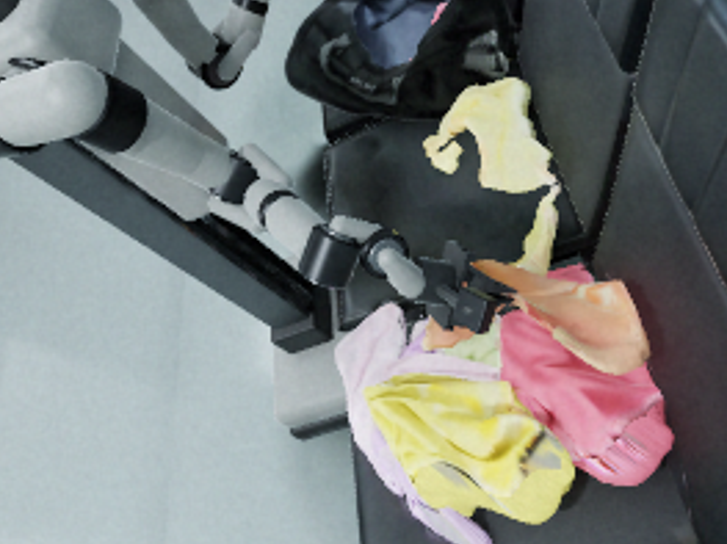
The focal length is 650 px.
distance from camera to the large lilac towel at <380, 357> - 3.7 feet
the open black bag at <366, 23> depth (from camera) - 5.4 feet
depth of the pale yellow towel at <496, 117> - 4.0 feet
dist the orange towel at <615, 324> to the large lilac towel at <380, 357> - 1.4 feet
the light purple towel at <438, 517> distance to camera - 3.1 feet
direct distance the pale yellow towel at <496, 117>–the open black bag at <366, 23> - 2.0 feet
